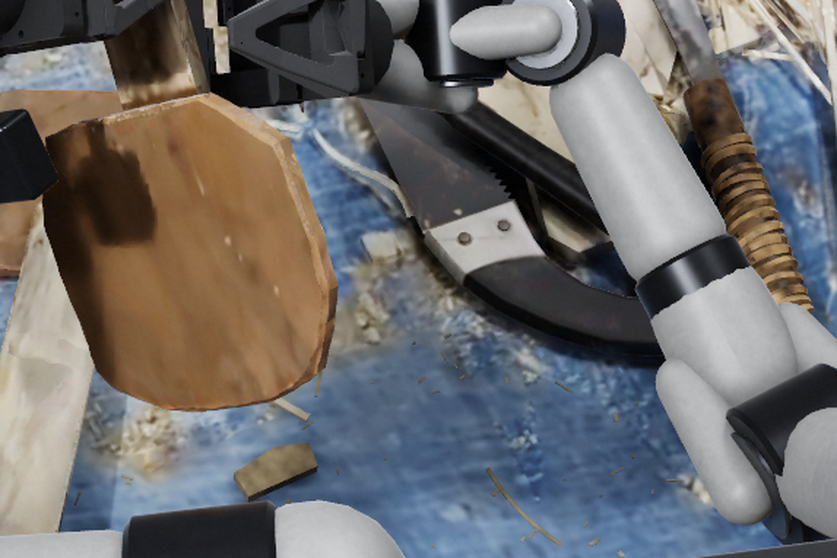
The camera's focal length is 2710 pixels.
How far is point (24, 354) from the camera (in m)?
1.842
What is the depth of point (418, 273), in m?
1.958
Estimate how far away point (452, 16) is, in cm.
152.3
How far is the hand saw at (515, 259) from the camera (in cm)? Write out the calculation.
Real size ≈ 24.9 cm
Edges: (371, 124), (615, 353)
Apparent size = sqrt((615 - 371)^2 + (353 - 124)^2) = 335 px
Distance from the camera = focal length * real size / apparent size = 2710 * 24.9 / 335 = 201.4 cm
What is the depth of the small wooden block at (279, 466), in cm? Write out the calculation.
Real size ≈ 5.7 cm
Edges: (236, 485), (312, 452)
Apparent size = sqrt((312 - 236)^2 + (485 - 452)^2) = 83 px
Distance from the camera = focal length * real size / apparent size = 2710 * 5.7 / 83 = 186.1 cm
